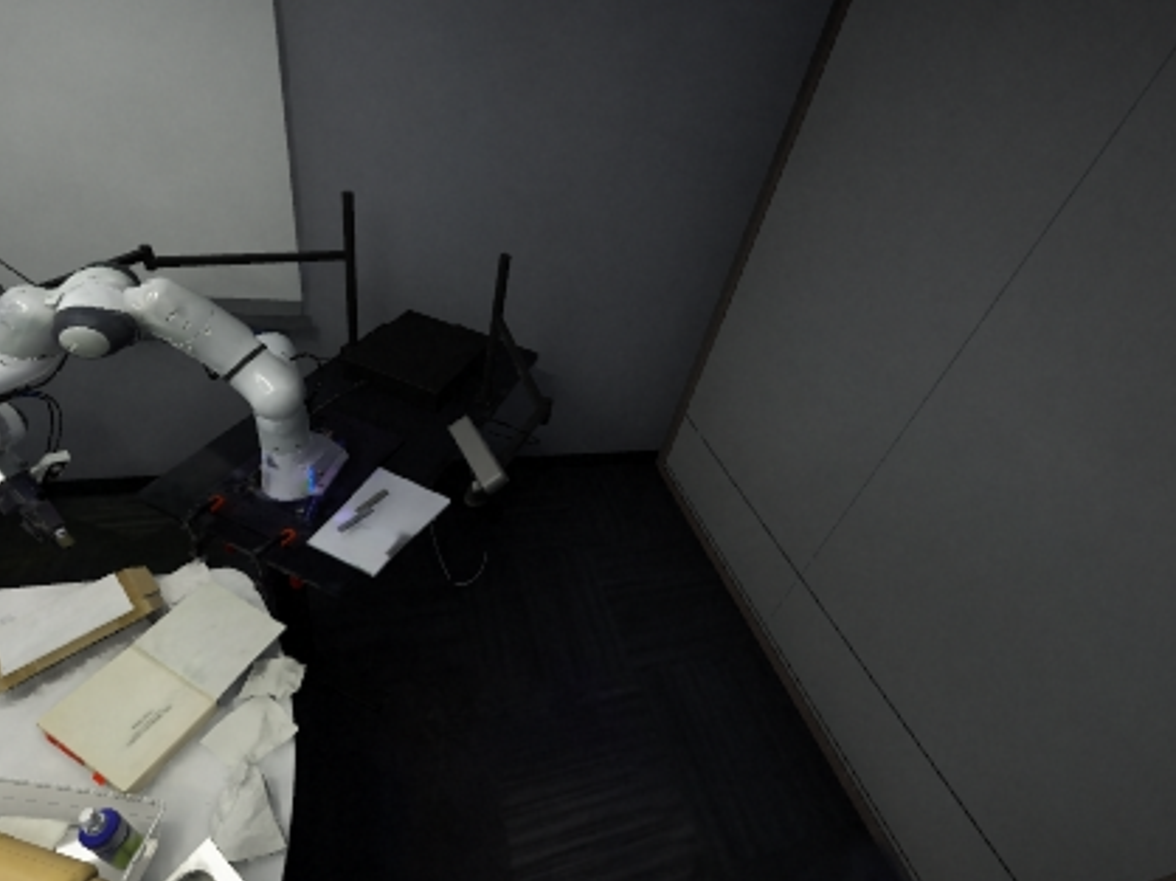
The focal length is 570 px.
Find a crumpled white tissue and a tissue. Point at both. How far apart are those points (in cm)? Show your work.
Crumpled white tissue: pixel (251, 840), depth ≈ 100.0 cm
Tissue: pixel (232, 733), depth ≈ 114.2 cm
Difference in the image plane ≈ 15.7 cm
Depth difference = 114.2 - 100.0 = 14.2 cm
Straight-line distance = √(difference in the image plane² + depth difference²) = √(15.7² + 14.2²) = 21.2 cm
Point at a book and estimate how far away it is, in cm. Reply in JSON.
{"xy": [198, 643], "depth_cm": 122.5}
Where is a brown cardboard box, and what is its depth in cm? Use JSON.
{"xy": [133, 584], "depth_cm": 128.8}
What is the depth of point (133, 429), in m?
2.204
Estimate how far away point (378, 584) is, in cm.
225.6
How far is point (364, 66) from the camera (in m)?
1.674
